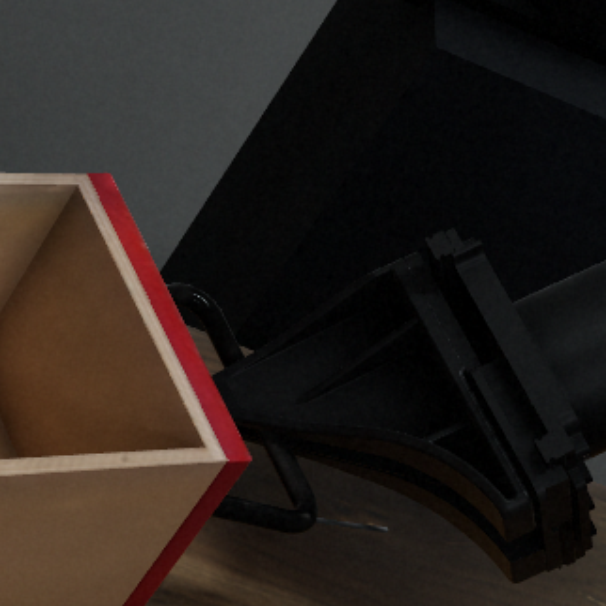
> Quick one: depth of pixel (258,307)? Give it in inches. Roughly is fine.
Roughly 50 in.
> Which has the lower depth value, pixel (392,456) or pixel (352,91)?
Pixel (392,456).
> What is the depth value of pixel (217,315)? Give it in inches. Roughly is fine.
Roughly 36 in.
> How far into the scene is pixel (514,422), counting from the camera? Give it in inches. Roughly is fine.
Roughly 33 in.
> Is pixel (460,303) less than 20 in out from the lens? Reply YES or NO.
NO.
